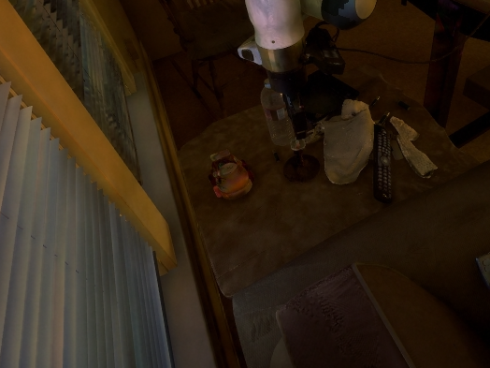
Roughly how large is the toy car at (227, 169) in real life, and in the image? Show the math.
Real span: about 12.6 cm
Opposite edges: (219, 151), (240, 196)
Apparent span = sqrt((240 - 219)^2 + (196 - 151)^2) = 50 px
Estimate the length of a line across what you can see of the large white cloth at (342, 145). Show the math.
Real span: about 15.6 cm
Opposite edges: (324, 162), (372, 120)
Apparent span = sqrt((372 - 324)^2 + (162 - 120)^2) = 64 px
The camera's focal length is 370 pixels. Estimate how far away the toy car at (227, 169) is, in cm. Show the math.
Depth = focal length * real span / apparent span = 370 * 12.6 / 50 = 93.2 cm
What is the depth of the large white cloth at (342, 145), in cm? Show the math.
Depth = focal length * real span / apparent span = 370 * 15.6 / 64 = 90.2 cm
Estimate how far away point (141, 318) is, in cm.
54.0
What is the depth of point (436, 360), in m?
0.38
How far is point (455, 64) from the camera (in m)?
1.14
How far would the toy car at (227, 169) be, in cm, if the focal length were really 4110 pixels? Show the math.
Depth = focal length * real span / apparent span = 4110 * 12.6 / 50 = 1035.7 cm
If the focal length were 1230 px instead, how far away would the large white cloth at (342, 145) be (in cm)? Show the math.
Depth = focal length * real span / apparent span = 1230 * 15.6 / 64 = 299.8 cm
